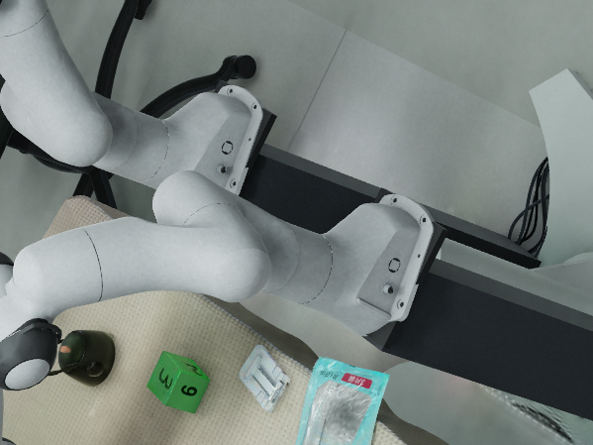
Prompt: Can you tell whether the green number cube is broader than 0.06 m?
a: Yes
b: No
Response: a

